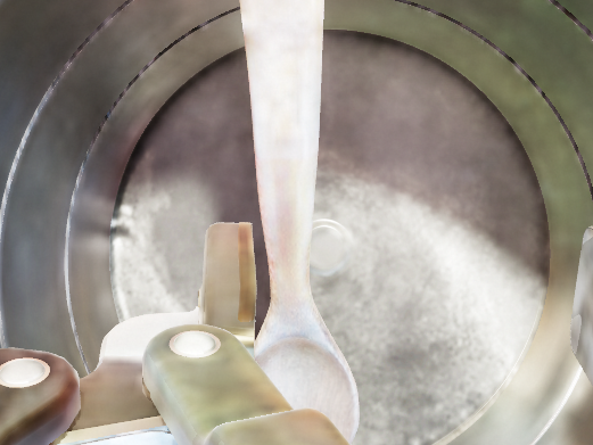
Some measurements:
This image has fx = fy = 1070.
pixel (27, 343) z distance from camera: 332 millimetres.
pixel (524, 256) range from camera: 419 millimetres.
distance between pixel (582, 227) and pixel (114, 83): 172 millimetres.
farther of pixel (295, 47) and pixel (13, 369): Pixel (295, 47).
